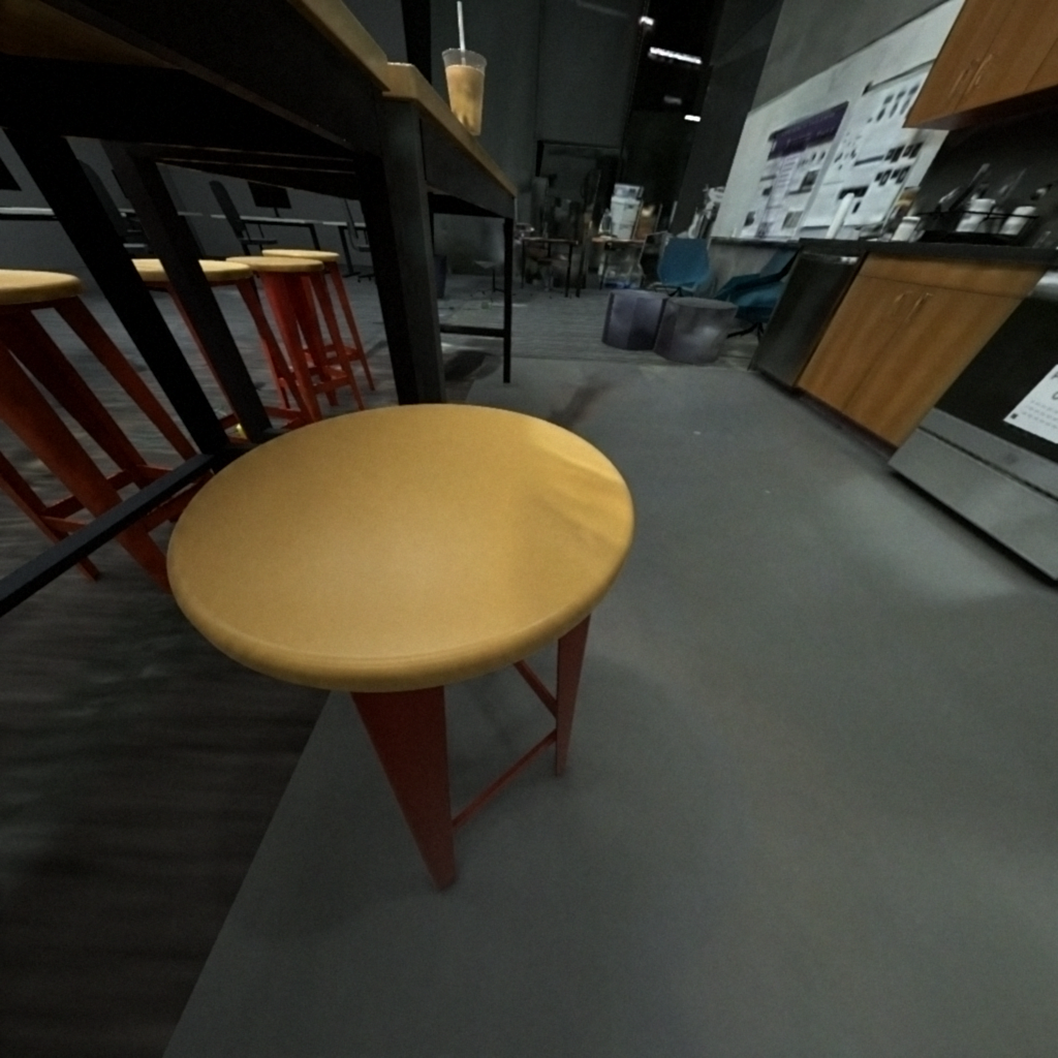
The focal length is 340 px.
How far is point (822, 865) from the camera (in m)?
0.62
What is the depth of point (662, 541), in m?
1.25
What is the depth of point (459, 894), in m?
0.57
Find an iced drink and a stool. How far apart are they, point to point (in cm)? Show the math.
Iced drink: at (458, 71), depth: about 78.2 cm
Stool: at (22, 400), depth: about 67.2 cm
Offset across the image: about 114.6 cm
Depth offset = 78.2 - 67.2 = 11.0 cm
Total distance = sqrt(offset across the image^2 + depth offset^2) = sqrt(114.6^2 + 11.0^2) = 115.1 cm
